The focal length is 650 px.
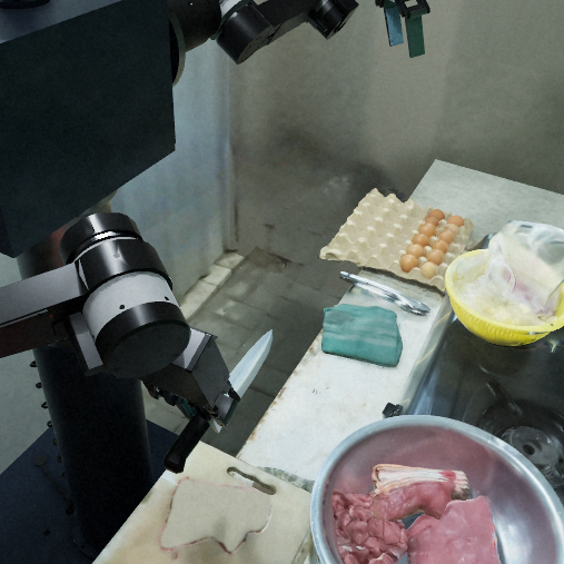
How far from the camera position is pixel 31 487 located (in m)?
1.430

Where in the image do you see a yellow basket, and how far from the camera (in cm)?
(533,334), 104.5 cm

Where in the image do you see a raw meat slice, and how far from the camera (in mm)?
(458,536), 818 mm

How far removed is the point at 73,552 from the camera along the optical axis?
1323 mm

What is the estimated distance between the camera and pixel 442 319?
1.270m

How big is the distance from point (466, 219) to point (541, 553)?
37.02 inches

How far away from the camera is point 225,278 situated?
2433mm

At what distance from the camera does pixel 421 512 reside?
85.6 cm

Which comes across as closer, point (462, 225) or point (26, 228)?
point (26, 228)

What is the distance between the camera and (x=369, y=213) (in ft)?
5.449

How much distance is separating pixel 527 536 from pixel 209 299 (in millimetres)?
1628

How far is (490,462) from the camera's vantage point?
893mm

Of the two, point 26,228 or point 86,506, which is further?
point 86,506

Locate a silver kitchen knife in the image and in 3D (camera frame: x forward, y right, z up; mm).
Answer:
(193, 429), at (744, -100, -167)

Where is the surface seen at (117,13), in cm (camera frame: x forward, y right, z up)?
(73.9, -18.7, 30.4)

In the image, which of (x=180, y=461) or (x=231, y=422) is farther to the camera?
(x=231, y=422)

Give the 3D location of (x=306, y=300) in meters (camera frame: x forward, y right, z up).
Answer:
(2.356, 0.089, -0.068)

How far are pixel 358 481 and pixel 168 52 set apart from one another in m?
0.627

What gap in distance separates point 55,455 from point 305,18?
1.083m

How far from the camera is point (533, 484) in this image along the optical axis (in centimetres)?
84.3
